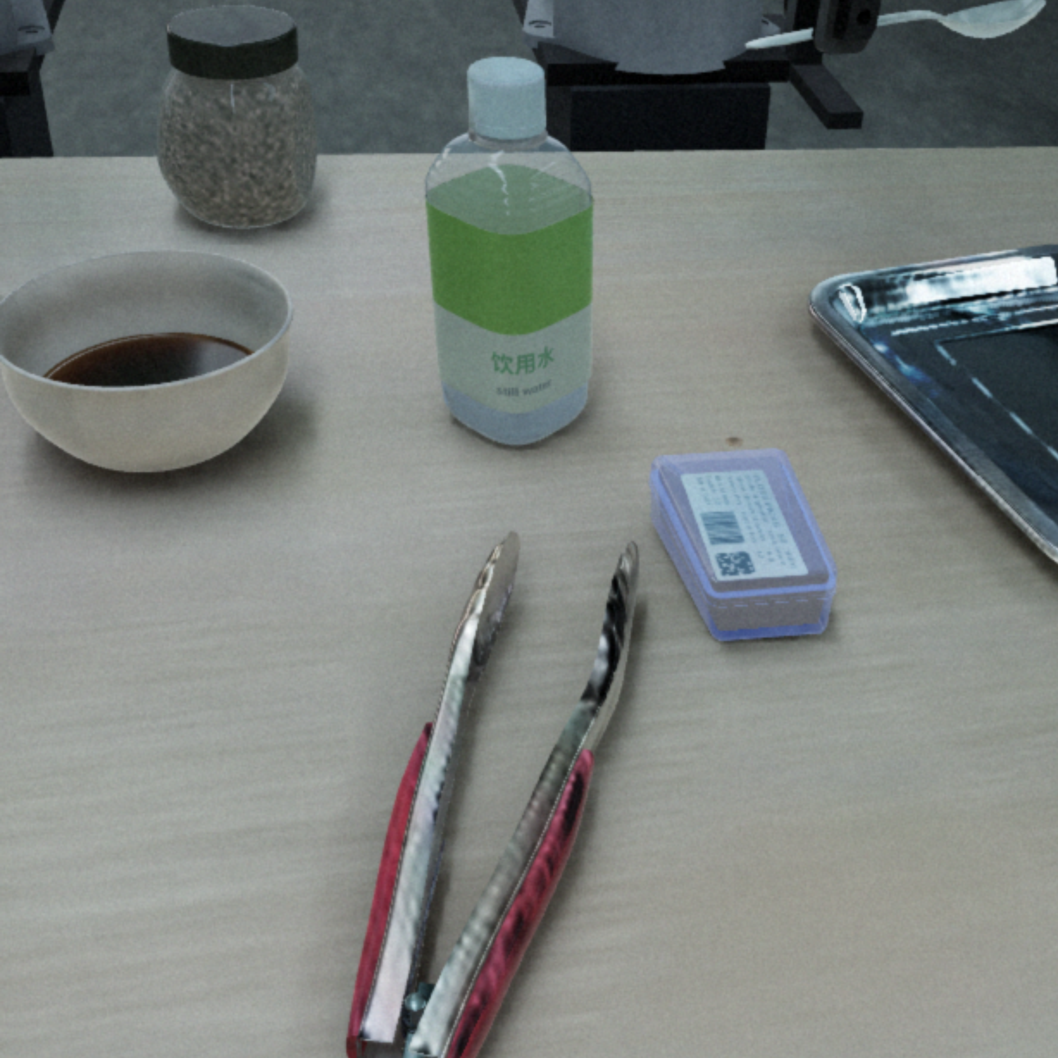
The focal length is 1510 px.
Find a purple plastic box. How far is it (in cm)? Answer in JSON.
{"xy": [702, 504], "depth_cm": 56.9}
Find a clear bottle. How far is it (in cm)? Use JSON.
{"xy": [509, 223], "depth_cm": 59.1}
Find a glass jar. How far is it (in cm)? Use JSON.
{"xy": [248, 168], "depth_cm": 77.5}
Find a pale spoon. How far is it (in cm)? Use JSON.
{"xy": [972, 19], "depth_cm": 61.1}
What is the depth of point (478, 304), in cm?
61.6
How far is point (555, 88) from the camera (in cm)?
108.8
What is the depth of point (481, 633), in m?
0.54
